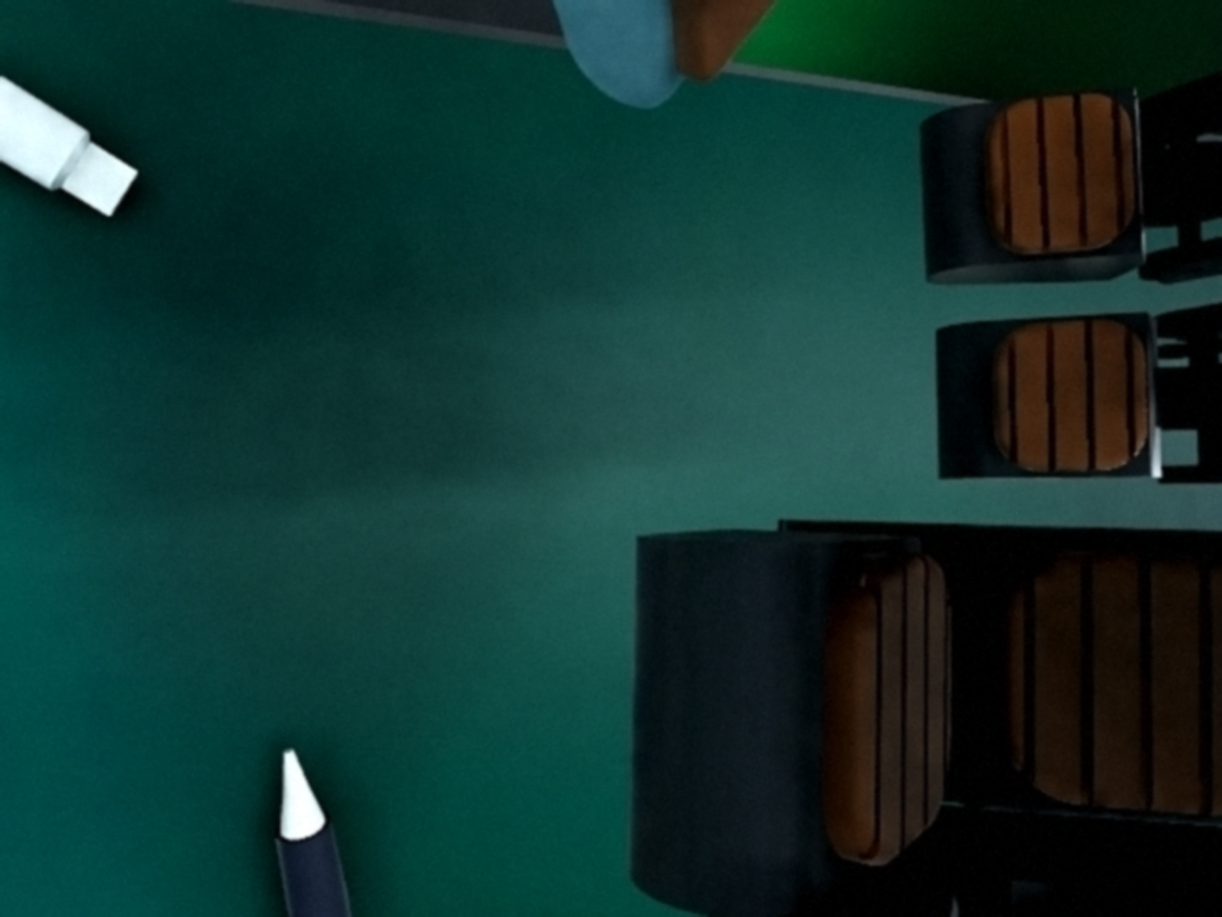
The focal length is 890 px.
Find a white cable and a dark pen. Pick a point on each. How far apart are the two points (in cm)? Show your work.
White cable: pixel (37, 140), depth ≈ 12.8 cm
Dark pen: pixel (308, 830), depth ≈ 16.1 cm
Gap in the image plane ≈ 11.6 cm
Depth gap = 16.1 - 12.8 = 3.3 cm
Total distance = √(gap in the image plane² + depth gap²) = √(11.6² + 3.3²) = 12.1 cm
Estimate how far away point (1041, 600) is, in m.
0.063
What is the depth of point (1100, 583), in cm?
6.2
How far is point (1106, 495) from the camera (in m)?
0.263
